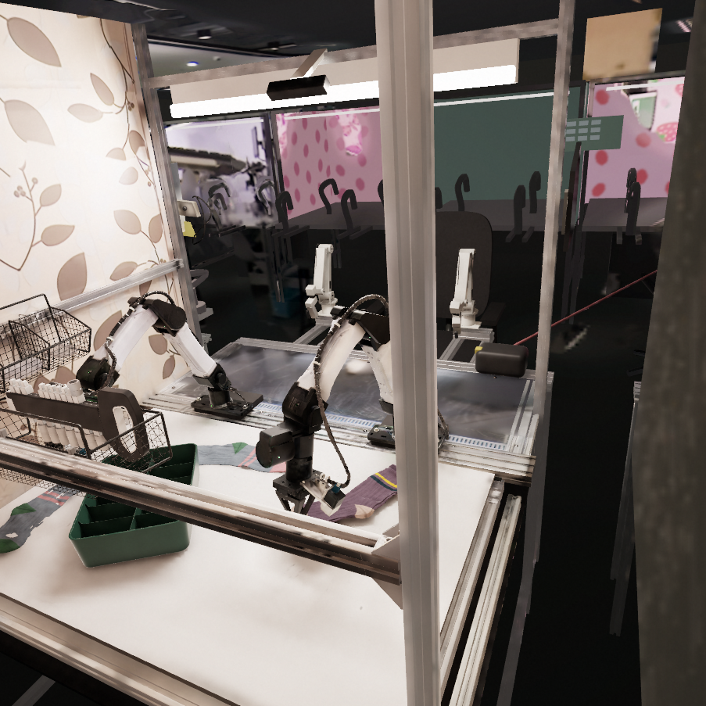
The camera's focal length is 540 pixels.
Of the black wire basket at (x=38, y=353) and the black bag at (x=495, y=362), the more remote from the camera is the black bag.
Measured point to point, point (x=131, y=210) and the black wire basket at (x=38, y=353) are 0.62 m apart.
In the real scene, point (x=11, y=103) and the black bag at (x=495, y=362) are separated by 1.54 m, point to point.
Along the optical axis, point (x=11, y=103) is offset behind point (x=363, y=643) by 0.38 m.
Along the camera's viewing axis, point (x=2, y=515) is 1.30 m out.
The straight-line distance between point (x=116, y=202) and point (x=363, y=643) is 1.39 m.
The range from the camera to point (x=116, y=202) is 1.62 m.
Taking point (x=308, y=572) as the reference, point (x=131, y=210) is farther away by 0.60 m.
